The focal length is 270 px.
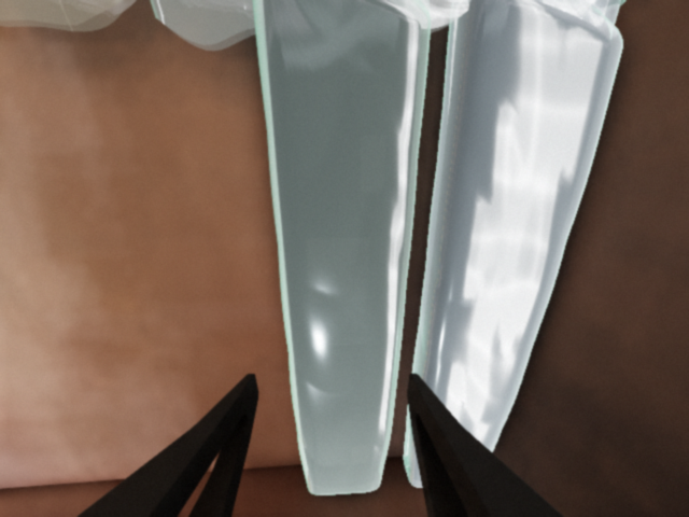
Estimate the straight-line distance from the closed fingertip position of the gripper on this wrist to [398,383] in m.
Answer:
0.076

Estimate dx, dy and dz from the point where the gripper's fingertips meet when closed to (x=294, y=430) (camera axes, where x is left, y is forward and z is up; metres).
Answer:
(0.030, 0.069, -0.065)

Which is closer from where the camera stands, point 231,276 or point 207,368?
point 231,276

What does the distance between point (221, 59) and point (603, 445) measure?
0.212 meters

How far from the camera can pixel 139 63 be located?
4.09 inches

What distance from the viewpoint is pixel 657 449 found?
90mm

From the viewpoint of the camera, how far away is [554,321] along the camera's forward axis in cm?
12.9

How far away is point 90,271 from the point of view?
135mm

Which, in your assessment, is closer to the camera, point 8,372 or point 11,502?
point 8,372

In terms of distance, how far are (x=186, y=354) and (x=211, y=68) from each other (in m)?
0.146

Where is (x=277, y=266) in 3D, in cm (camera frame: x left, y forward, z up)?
(3.5, 14.0, -0.4)

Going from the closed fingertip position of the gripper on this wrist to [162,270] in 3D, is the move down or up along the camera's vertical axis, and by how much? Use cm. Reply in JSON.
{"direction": "up", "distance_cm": 4.9}

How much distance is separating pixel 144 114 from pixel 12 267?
10.4 cm

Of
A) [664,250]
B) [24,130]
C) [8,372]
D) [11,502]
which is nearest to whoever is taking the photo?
[664,250]

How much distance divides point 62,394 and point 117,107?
0.172 m

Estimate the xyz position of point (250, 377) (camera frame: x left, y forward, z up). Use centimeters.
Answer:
(3.9, 11.2, -4.9)

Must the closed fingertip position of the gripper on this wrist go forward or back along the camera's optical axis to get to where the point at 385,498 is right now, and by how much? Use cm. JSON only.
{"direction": "forward", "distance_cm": 6.3}

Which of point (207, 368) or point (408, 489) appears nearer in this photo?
point (207, 368)

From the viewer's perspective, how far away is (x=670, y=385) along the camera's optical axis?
8.6 centimetres

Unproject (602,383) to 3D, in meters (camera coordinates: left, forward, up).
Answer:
(-0.101, 0.107, -0.049)

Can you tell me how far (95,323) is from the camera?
0.147 meters

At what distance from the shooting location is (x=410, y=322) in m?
0.159

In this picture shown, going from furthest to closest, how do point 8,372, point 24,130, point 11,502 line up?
1. point 11,502
2. point 8,372
3. point 24,130

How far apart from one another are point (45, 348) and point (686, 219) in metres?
0.284

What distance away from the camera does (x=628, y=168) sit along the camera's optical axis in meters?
0.097

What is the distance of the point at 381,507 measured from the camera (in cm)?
17.9
